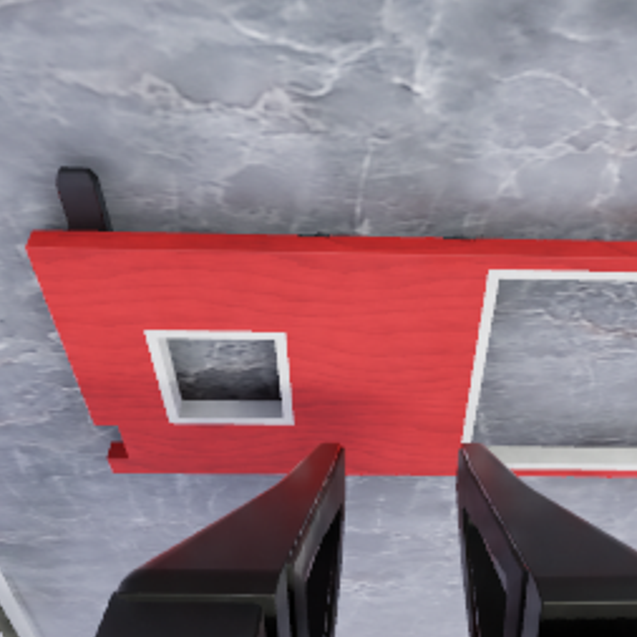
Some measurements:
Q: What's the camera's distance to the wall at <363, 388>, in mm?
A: about 213 mm
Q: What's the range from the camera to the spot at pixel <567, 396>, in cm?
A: about 22.7 cm
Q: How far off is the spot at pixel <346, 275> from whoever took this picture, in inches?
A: about 7.3 in
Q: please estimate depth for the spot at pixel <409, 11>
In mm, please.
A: about 152 mm
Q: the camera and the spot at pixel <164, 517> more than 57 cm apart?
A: no
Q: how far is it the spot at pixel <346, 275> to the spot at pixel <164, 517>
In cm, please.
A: about 13.7 cm
